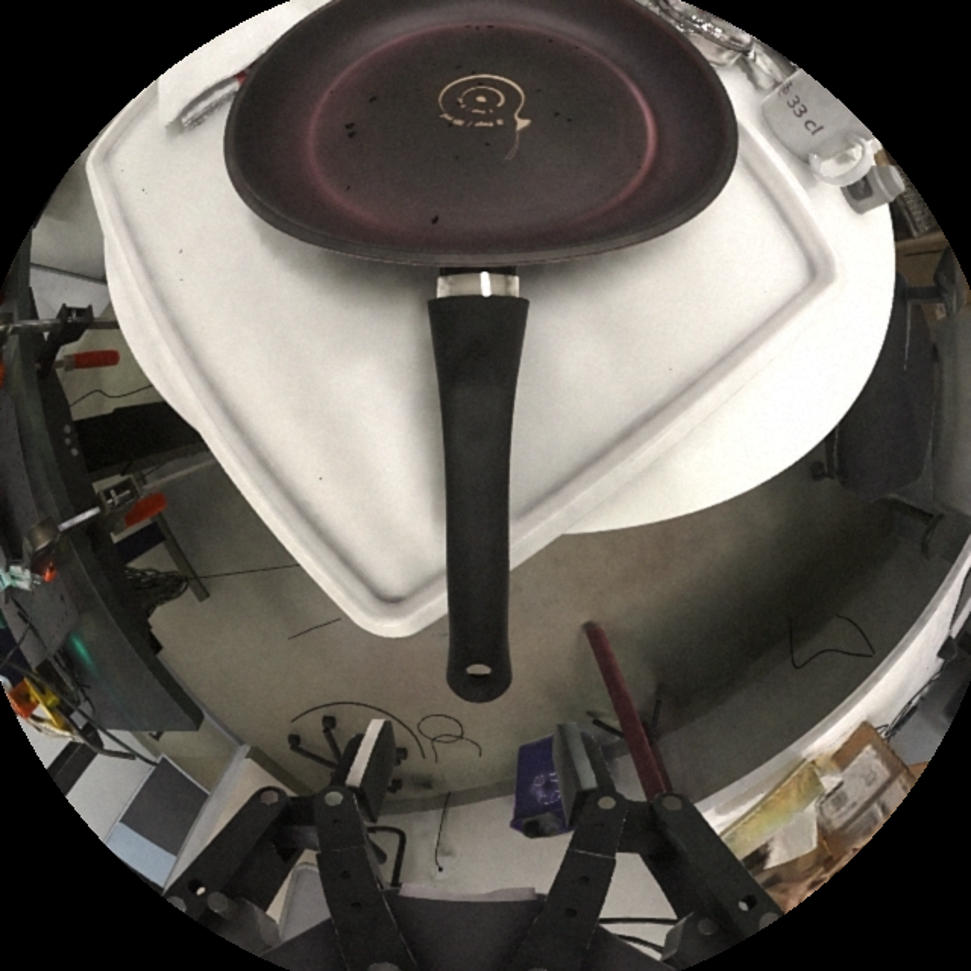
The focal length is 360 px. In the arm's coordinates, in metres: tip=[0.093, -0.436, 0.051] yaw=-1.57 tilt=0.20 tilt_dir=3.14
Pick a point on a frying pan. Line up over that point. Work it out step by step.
Frying pan: pixel (343, 137)
Going straight down, the gripper lands at: (476, 676)
Gap right in the image: about -0.089 m
Gap up in the image: about 0.309 m
Image right, in the arm's axes = (cos(yaw), sin(yaw)) = (cos(-1.57), sin(-1.57)) = (0.001, -1.000)
Image up, in the arm's axes = (-sin(yaw), cos(yaw)) = (1.000, 0.001)
Move = gap right * image right + gap up * image up = -0.089 * (0.001, -1.000) + 0.309 * (1.000, 0.001) = (0.309, 0.089) m
Goal = tip + move = (0.093, -0.436) + (0.309, 0.089) = (0.402, -0.347) m
Distance to move = sqrt(0.309^2 + 0.089^2) = 0.322 m
Already lined up (within 0.02 m)? 0.322 >= 0.02, so no
